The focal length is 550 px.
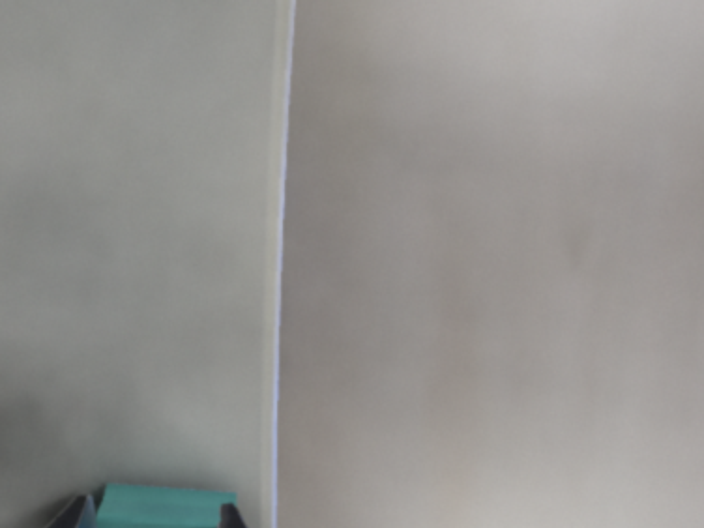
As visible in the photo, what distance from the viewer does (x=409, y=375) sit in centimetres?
17.2

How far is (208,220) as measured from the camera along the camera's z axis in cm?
9.7

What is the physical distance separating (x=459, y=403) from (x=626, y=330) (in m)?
0.052

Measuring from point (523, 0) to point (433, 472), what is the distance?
0.135m

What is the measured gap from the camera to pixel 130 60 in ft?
0.302

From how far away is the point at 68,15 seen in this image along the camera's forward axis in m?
0.089

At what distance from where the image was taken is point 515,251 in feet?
0.577

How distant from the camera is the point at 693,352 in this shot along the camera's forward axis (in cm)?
19.0

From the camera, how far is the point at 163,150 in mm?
94

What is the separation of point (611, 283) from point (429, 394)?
0.060 metres

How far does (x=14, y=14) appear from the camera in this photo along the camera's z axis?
0.087 m

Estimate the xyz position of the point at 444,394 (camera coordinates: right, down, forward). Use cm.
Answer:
(2.6, 4.1, 17.5)

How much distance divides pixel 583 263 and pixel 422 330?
1.92 inches

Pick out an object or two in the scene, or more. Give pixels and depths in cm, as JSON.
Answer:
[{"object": "teal binder clip", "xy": [139, 510], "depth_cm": 8.8}]

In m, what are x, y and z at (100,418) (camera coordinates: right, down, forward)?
(-0.049, 0.030, 0.095)
